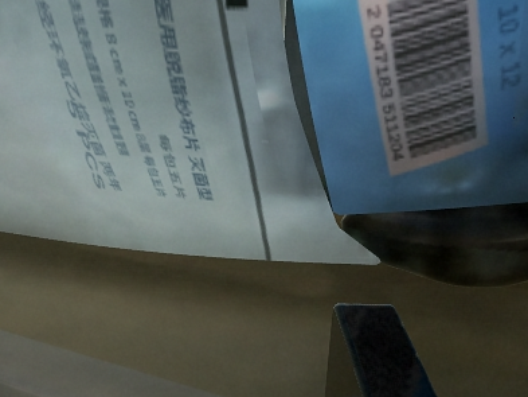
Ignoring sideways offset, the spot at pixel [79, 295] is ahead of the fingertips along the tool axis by 6.9 centimeters.
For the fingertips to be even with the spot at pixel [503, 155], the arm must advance 3.1 centimeters.
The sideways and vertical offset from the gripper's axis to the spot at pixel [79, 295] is 2.0 centimeters left and 2.6 centimeters down.
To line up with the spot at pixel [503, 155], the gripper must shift right.
